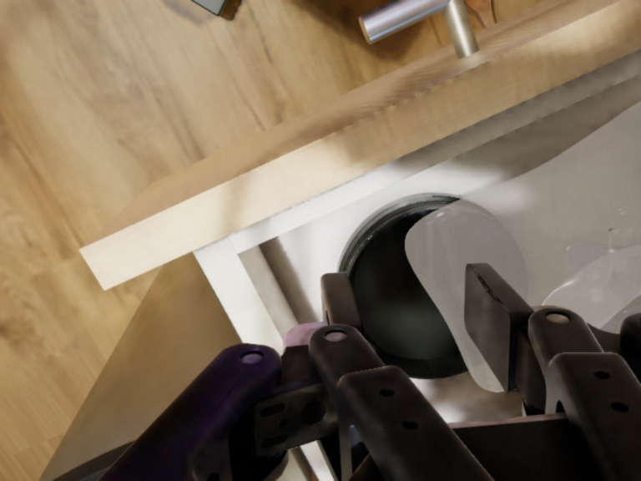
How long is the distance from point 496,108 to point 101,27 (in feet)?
2.933

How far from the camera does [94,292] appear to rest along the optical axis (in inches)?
42.34

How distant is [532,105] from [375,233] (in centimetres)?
9.1

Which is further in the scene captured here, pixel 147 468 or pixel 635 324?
pixel 635 324

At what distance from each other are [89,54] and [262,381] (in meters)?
0.972

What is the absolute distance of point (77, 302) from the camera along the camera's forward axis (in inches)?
42.51

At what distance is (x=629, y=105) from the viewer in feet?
0.951

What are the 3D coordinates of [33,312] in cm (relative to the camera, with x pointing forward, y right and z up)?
(108.1, -54.3, -13.7)

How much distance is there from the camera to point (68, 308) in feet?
3.551

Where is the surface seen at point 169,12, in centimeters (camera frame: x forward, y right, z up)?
(93.3, -24.6, 37.1)

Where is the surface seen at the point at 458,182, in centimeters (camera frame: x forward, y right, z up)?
(29.7, 7.2, 3.0)

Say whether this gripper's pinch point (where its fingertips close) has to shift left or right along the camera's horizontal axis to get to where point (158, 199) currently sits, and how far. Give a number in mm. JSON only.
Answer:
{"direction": "left", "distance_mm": 94}

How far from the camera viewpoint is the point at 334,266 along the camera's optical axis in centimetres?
30.8

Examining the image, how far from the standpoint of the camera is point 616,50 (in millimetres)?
200

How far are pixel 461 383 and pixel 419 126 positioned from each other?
0.610 feet

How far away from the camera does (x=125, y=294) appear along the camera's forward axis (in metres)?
1.080

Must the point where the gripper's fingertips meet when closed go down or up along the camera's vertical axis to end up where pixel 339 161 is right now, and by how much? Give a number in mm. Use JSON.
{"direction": "up", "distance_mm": 46}

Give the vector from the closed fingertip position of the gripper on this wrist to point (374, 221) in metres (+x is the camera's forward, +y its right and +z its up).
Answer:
(0.117, 0.002, 0.027)

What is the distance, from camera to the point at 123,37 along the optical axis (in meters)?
0.940

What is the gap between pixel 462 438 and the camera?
3.66 inches

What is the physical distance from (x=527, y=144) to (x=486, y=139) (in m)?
0.067

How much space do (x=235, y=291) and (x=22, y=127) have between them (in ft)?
2.916

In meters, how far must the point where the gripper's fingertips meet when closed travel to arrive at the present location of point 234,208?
0.074

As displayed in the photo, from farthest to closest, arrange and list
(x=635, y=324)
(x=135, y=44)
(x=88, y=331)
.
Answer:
(x=88, y=331) > (x=135, y=44) > (x=635, y=324)

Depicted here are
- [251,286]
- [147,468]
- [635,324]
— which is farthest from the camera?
[251,286]

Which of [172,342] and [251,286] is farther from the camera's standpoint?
[172,342]
